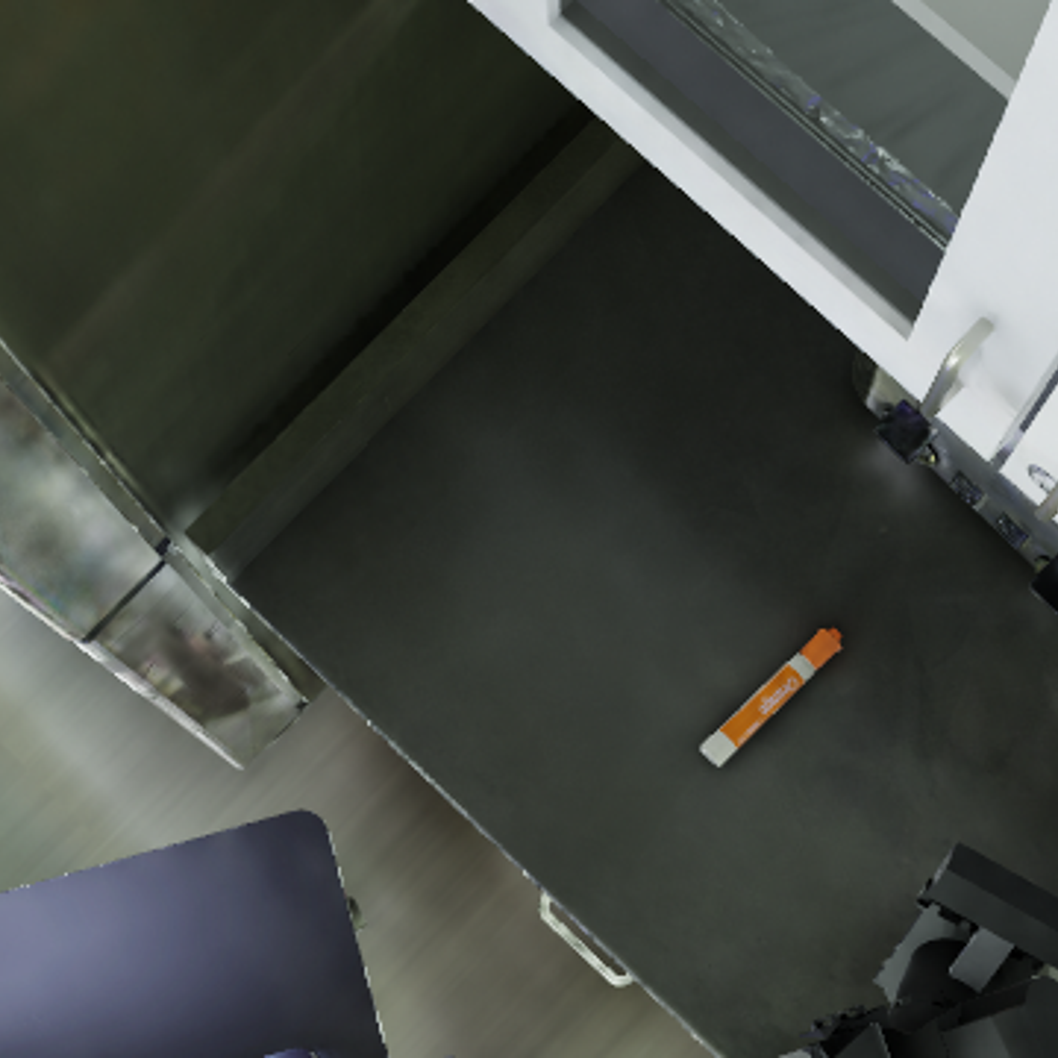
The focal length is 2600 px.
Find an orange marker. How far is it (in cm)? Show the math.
Position in the image: (724, 745)
Endpoints: (708, 757), (808, 661)
Span in the image = √((808 - 708)² + (757 - 661)²) = 139 px
Actual span ≈ 9.2 cm
Distance from the camera = focal length × actual span / span in the image = 2600 × 9.2 / 139 = 172.1 cm
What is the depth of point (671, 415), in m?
1.78
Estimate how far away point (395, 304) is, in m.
1.76
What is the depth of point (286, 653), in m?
2.30
